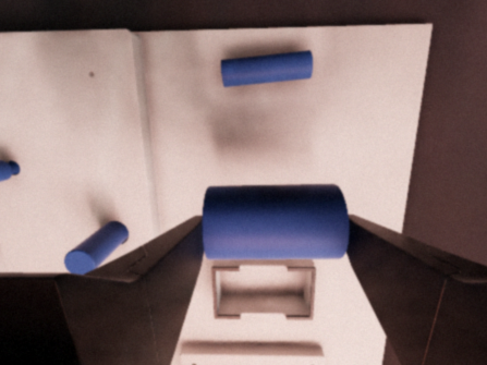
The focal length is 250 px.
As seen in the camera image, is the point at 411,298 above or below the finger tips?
The point at 411,298 appears below the finger tips in the camera image.
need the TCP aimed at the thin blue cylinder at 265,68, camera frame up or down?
That's a move up.
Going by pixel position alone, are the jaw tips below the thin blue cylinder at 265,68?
Yes.
